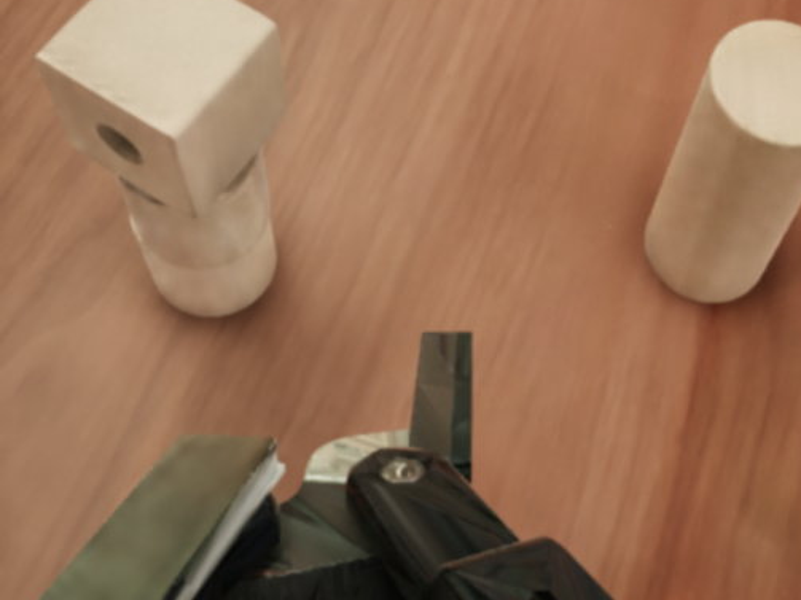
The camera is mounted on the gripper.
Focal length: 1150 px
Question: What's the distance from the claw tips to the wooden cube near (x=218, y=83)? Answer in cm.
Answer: 8.9 cm

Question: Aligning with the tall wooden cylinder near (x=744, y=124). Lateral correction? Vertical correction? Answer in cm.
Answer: right by 2.5 cm / up by 2.2 cm

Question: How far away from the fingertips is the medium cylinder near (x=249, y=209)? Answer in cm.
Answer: 9.9 cm

